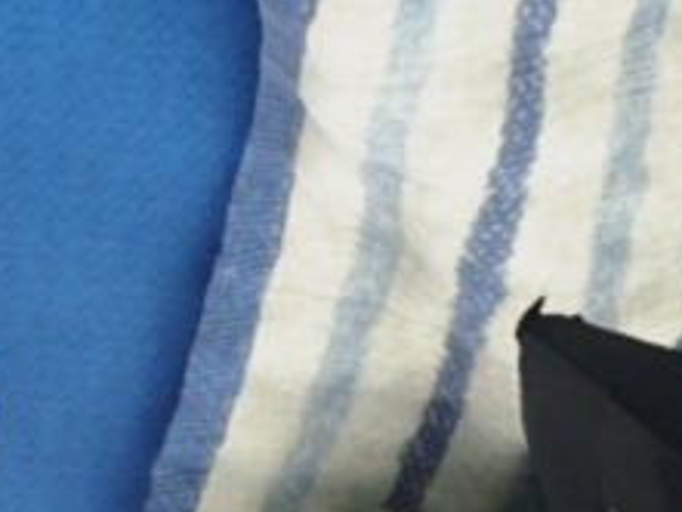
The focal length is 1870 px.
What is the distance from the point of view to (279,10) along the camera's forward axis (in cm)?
17.0

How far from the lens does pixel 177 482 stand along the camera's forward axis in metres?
0.213

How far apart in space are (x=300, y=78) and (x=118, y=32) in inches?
0.93

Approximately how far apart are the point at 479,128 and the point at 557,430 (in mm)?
35

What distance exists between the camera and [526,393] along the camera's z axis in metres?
0.164

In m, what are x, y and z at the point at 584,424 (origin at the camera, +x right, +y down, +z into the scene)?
(0.019, 0.013, 0.146)

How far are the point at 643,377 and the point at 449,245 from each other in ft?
0.164

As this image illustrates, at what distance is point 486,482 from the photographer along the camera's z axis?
0.692ft

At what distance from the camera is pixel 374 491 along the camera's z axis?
217 mm

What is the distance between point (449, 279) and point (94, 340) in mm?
43

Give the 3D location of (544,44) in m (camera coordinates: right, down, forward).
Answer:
(0.019, -0.020, 0.177)

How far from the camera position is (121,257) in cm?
20.4

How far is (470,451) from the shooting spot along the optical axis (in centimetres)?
21.0

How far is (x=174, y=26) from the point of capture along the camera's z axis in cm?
19.1

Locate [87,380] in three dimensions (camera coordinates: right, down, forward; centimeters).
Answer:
(-2.9, 1.4, 21.2)

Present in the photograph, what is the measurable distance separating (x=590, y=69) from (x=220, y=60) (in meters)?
0.039

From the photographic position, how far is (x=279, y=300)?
0.667 ft
